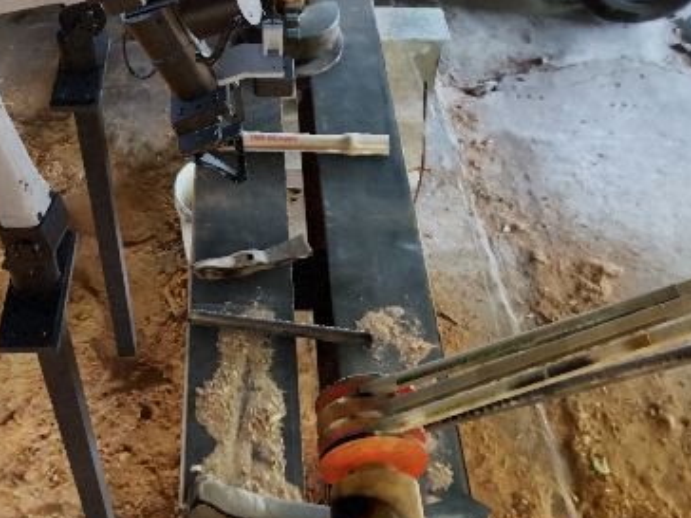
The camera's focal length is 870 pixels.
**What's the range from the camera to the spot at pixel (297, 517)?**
966 mm.

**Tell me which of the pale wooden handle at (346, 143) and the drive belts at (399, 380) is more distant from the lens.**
The pale wooden handle.

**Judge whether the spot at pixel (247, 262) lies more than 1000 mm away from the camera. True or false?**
True.

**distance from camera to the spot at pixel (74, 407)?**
1369 mm.

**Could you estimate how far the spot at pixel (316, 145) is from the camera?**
1408 mm.

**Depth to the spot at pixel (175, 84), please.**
876 mm.

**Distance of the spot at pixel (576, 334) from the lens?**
643 mm.

